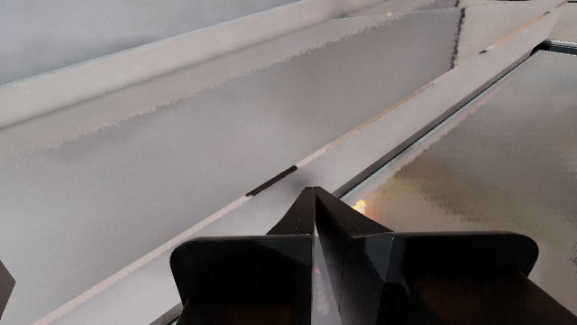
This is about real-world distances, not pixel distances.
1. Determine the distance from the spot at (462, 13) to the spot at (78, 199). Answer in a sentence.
A string stretched from the spot at (462, 13) to the spot at (78, 199) would measure 0.456 meters.
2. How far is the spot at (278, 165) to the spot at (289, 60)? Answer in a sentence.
distance from the spot at (278, 165) to the spot at (289, 60) is roughly 0.218 meters
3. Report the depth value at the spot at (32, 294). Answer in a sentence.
The spot at (32, 294) has a depth from the camera of 0.071 meters.
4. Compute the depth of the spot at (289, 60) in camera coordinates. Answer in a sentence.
The camera sees the spot at (289, 60) at a depth of 0.263 meters.
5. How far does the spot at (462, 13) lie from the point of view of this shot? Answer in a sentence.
The camera depth at the spot at (462, 13) is 0.264 meters.
